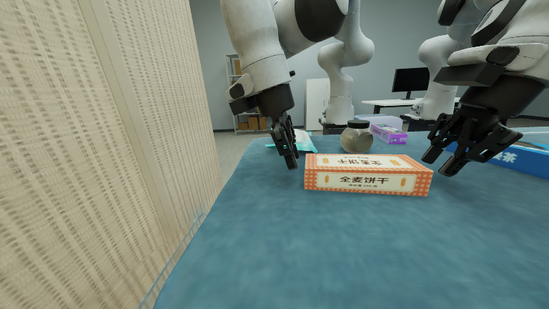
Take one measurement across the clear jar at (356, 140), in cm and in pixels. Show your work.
Physical size ≈ 7.5 cm
Opposite edges: (356, 128), (356, 152)
Size in pixels = 152 − 128 = 24 px
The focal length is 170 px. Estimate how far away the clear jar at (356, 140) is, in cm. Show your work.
Distance from the camera = focal length × physical size ÷ size in pixels = 170 × 7.5 ÷ 24 = 53.1 cm
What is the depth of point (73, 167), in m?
0.40
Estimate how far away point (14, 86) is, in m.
0.32
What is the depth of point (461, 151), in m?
0.29
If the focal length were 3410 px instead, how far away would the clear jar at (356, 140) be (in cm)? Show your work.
Distance from the camera = focal length × physical size ÷ size in pixels = 3410 × 7.5 ÷ 24 = 1065.6 cm
